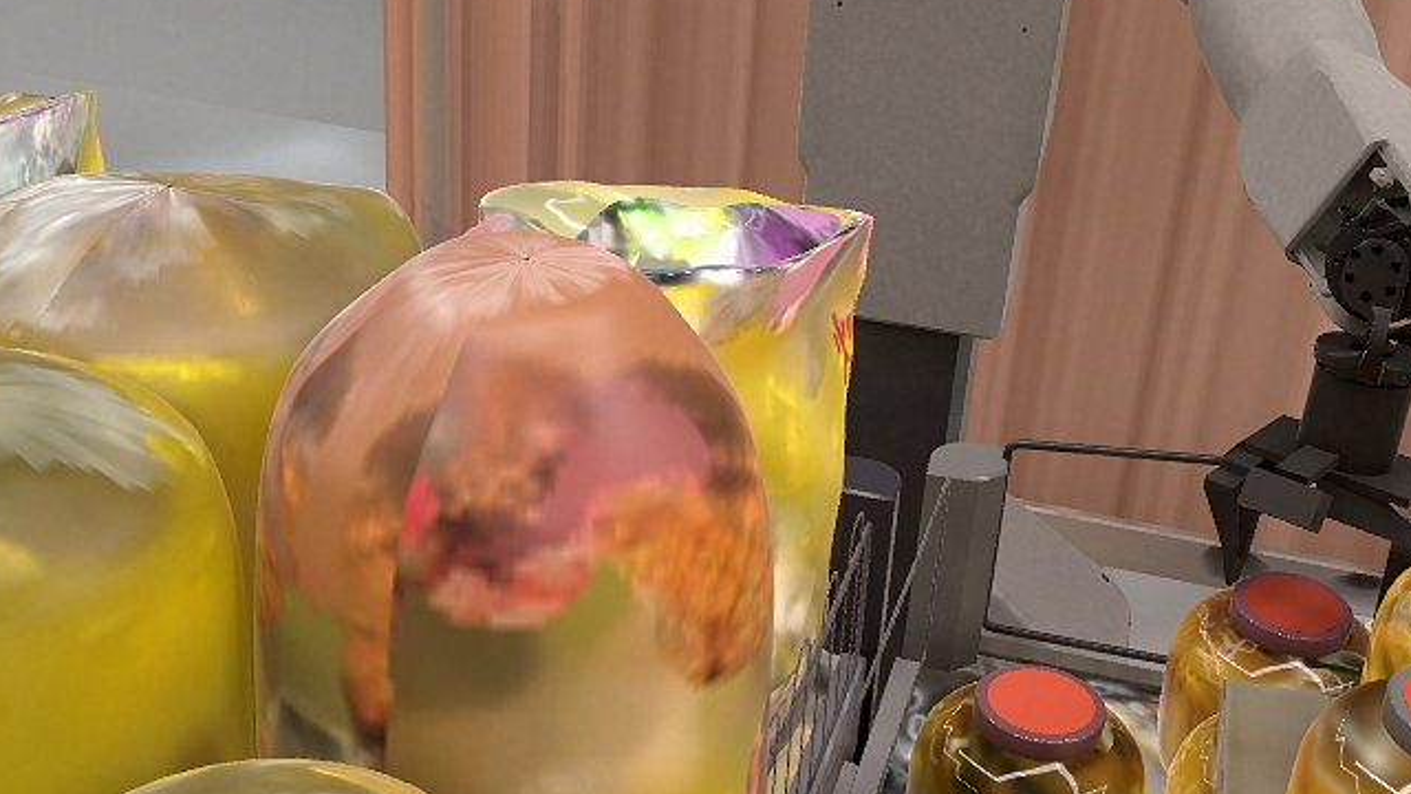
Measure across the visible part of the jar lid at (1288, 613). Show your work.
Actual span ~ 7.2 cm
Edge pixels: (1230, 599), (1351, 629)
Span in pixels = sqrt((1351 - 1230)**2 + (629 - 599)**2) = 125 px
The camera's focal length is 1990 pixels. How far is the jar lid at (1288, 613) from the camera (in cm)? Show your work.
Depth = focal length * actual span / span in pixels = 1990 * 7.2 / 125 = 114.6 cm
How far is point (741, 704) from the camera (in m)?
0.94
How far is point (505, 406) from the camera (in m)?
0.85
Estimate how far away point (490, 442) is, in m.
0.84
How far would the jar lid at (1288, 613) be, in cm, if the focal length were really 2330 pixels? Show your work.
Depth = focal length * actual span / span in pixels = 2330 * 7.2 / 125 = 134.2 cm
